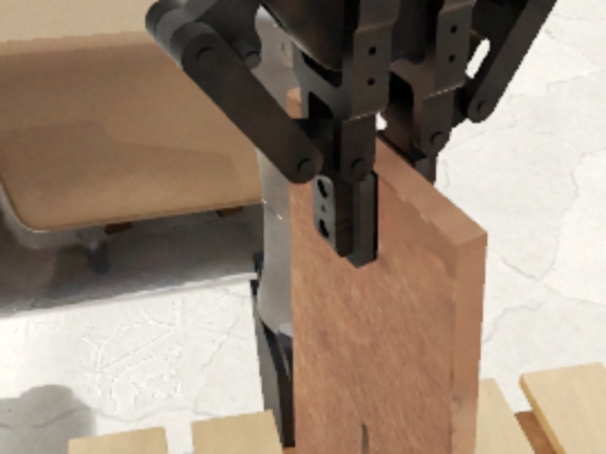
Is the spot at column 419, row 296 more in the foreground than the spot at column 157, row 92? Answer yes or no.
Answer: Yes.
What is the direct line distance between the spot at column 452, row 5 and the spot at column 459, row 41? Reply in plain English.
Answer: The Euclidean distance from the spot at column 452, row 5 to the spot at column 459, row 41 measures 1.4cm.
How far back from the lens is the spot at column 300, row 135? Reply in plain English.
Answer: Looking through the camera, the spot at column 300, row 135 is about 21.7cm away.
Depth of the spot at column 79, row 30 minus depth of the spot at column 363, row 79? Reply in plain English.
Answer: The spot at column 79, row 30 is farther from the camera than the spot at column 363, row 79 by 102.8cm.
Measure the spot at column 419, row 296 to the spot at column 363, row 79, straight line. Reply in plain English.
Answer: In the real scene, the spot at column 419, row 296 and the spot at column 363, row 79 are separated by 7.3cm, point to point.
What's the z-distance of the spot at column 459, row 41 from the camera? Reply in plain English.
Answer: Seen from the camera, the spot at column 459, row 41 lies at a depth of 22.0cm.
